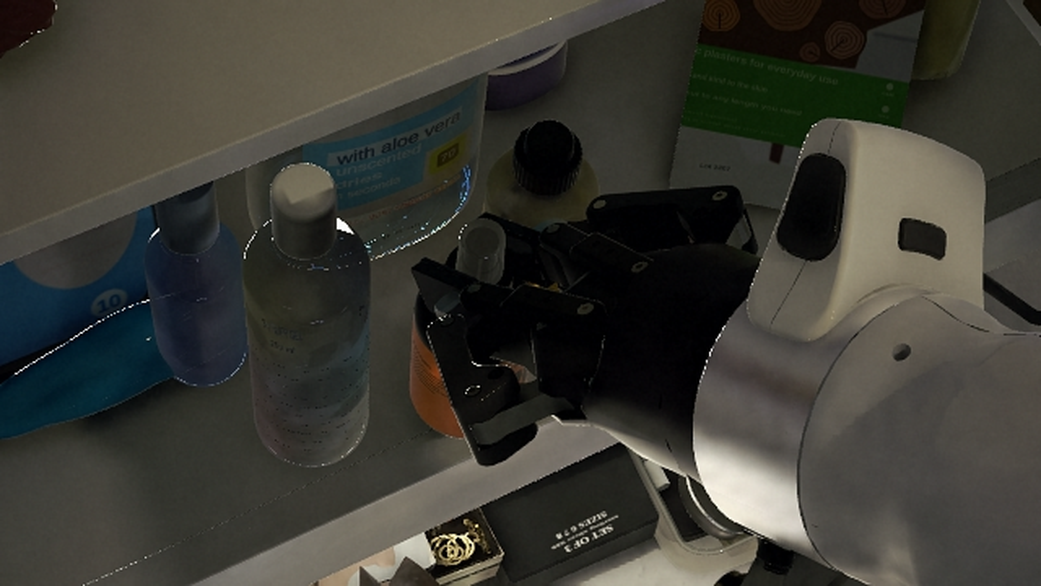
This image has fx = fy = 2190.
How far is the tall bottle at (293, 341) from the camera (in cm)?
83.7
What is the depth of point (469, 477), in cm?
92.4
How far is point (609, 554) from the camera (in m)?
1.465
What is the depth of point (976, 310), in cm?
63.6
